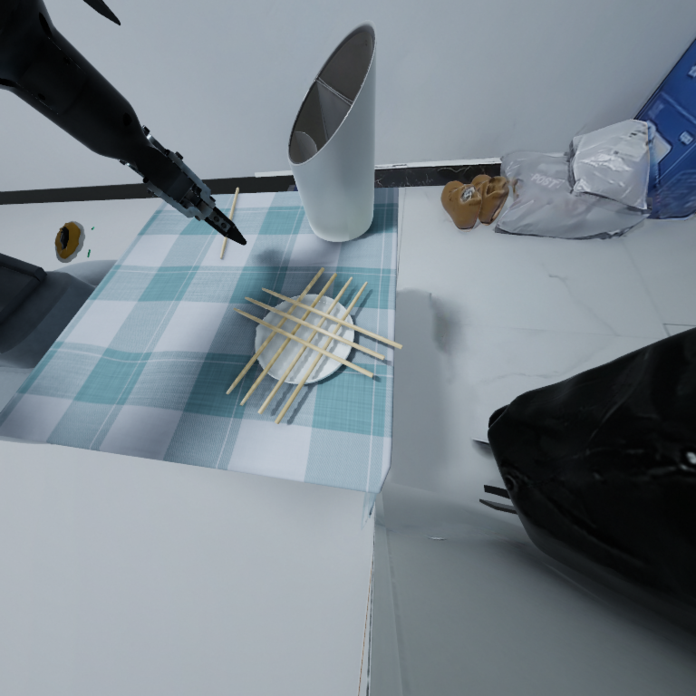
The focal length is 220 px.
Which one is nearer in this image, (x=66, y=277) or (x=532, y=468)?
(x=532, y=468)

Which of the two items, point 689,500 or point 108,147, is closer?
point 689,500

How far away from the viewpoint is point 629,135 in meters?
0.757

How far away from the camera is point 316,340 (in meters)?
0.267

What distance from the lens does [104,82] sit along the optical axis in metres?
0.153

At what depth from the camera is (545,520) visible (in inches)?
6.51

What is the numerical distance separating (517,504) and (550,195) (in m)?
1.117

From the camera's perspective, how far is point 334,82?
0.877 ft

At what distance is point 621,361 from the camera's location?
15.1cm

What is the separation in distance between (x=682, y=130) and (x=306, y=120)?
122.8cm

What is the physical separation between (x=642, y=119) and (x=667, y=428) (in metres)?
1.397

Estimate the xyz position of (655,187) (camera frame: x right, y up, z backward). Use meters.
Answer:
(1.062, 0.555, -0.747)

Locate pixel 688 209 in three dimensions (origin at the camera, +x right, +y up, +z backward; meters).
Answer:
(1.221, 0.496, -0.777)

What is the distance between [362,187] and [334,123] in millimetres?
76

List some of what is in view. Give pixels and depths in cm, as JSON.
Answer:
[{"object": "white container", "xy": [343, 211], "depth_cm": 29.8}, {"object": "large grey package", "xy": [541, 210], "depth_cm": 81.9}, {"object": "small white parcel", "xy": [607, 174], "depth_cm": 73.0}]

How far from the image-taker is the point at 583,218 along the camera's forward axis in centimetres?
80.7

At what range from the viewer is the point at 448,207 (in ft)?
3.124

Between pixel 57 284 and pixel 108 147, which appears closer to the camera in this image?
pixel 108 147
